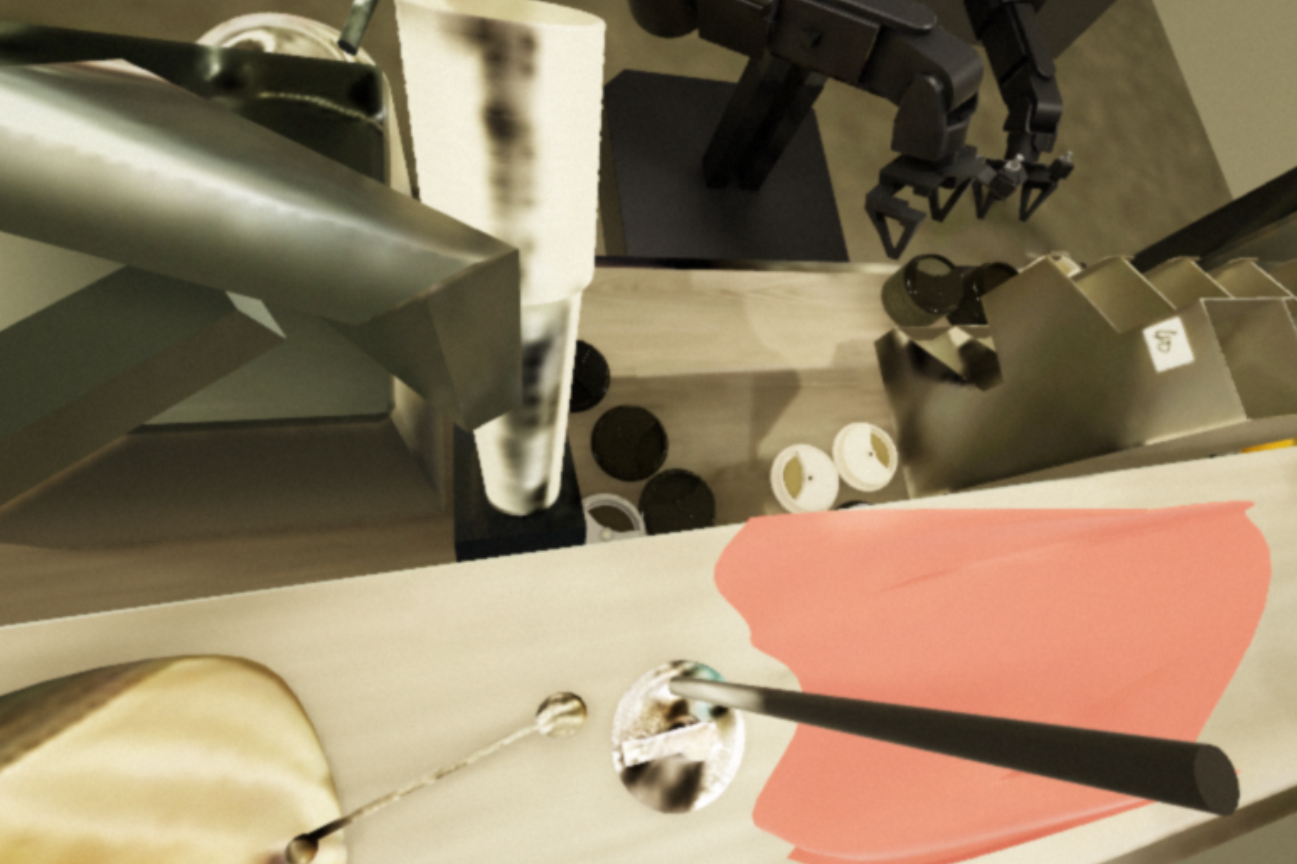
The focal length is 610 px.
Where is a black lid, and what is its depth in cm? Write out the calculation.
Pixel: (632, 442)
Edges: (591, 442), (668, 442)
Apparent span = 668 − 591 = 77 px
True span ≈ 9.0 cm
Depth = focal length × true span ÷ apparent span = 610 × 9.0 ÷ 77 = 71.3 cm
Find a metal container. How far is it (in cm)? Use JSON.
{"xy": [1070, 408], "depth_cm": 59.0}
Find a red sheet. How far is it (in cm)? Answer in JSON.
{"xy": [944, 730], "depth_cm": 15.1}
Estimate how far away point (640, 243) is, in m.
1.446
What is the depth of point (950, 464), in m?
0.746
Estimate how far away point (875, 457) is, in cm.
80.5
